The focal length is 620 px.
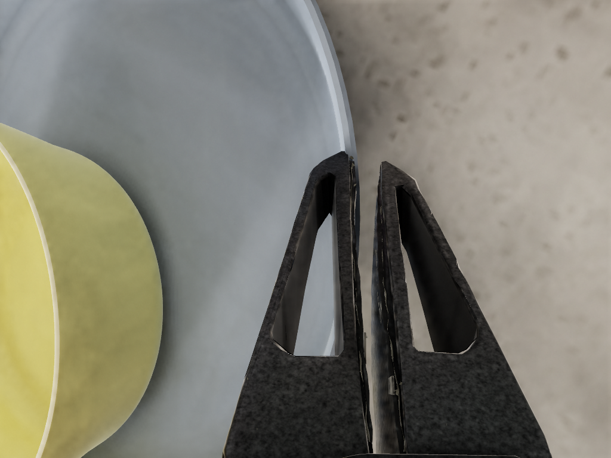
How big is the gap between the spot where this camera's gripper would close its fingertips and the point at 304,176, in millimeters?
37

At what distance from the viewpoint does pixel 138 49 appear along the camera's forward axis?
0.635ft

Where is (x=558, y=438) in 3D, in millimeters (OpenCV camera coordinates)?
(63, 52, 153)

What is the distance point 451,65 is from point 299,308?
9.1 cm

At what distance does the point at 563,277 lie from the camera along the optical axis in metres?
0.15

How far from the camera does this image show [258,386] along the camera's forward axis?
0.251ft

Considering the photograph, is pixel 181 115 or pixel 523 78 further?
pixel 181 115

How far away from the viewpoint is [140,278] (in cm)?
17.2

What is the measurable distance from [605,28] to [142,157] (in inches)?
5.28

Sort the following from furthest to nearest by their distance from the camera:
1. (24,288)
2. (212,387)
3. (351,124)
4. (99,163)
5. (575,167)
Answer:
(24,288)
(99,163)
(212,387)
(575,167)
(351,124)

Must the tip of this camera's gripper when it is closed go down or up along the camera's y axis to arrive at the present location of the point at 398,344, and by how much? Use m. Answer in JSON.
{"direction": "down", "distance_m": 0.025}

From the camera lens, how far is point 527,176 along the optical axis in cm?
15.6

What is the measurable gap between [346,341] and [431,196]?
0.307 feet

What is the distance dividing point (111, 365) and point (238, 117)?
75 mm

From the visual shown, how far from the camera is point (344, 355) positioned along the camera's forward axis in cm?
8.1

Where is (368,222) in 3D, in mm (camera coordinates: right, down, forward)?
(18, -2, 178)

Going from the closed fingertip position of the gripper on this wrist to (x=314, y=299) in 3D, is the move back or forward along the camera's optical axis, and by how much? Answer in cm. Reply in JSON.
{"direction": "forward", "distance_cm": 3.4}

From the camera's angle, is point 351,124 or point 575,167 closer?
point 351,124

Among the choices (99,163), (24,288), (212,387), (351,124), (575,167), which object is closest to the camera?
(351,124)

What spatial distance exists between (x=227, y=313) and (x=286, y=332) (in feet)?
0.27

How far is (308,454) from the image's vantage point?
6.9 cm

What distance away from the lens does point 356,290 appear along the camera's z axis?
9.2 cm

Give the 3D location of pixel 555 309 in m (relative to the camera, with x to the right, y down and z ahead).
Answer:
(0.062, 0.020, 0.153)

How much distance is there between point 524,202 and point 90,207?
4.44 inches

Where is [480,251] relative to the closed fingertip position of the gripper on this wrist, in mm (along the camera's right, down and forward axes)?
(36, 15, 36)

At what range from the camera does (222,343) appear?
0.18 meters

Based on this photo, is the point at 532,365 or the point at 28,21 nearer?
the point at 532,365
